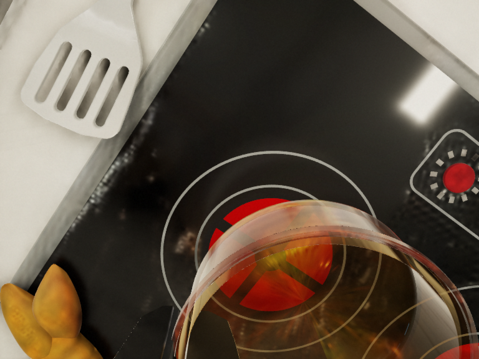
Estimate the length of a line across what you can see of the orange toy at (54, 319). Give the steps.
True size ≈ 2.9 cm
Opposite edges: (13, 336), (81, 310)
Size in the image = sqrt((81 - 13)^2 + (336 - 310)^2) = 73 px
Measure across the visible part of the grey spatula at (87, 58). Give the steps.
True size ≈ 3.3 cm
Opposite edges: (50, 42), (137, 80)
Size in the image = sqrt((137 - 50)^2 + (80 - 42)^2) = 95 px
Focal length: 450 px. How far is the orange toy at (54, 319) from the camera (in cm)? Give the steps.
Depth = focal length * true size / size in the image = 450 * 2.9 / 73 = 17.9 cm
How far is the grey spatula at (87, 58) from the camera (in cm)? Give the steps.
Depth = focal length * true size / size in the image = 450 * 3.3 / 95 = 15.6 cm
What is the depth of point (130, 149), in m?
0.175
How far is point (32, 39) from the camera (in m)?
0.167
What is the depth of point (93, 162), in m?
0.176
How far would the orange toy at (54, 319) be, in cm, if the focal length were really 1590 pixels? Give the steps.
Depth = focal length * true size / size in the image = 1590 * 2.9 / 73 = 63.2 cm
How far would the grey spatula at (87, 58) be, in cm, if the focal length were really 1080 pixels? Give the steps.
Depth = focal length * true size / size in the image = 1080 * 3.3 / 95 = 37.5 cm
